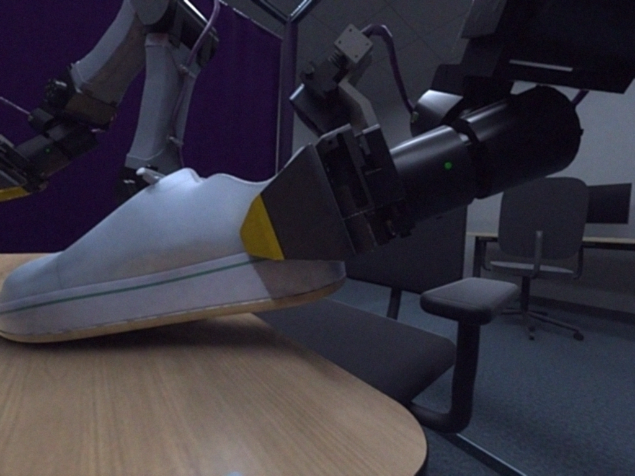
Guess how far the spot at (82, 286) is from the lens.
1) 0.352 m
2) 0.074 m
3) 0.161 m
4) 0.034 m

3) 0.161 m

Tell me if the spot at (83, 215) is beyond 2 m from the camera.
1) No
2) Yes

1) No

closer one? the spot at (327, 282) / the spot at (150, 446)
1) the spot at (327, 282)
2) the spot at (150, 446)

2) the spot at (150, 446)

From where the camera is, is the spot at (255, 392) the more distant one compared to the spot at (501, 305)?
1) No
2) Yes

1) No

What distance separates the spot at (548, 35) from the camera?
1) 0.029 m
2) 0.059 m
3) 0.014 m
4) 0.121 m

4) 0.121 m

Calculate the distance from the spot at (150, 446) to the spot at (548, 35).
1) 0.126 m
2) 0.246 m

2) 0.246 m

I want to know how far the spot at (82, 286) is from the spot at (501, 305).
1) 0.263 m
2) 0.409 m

2) 0.409 m

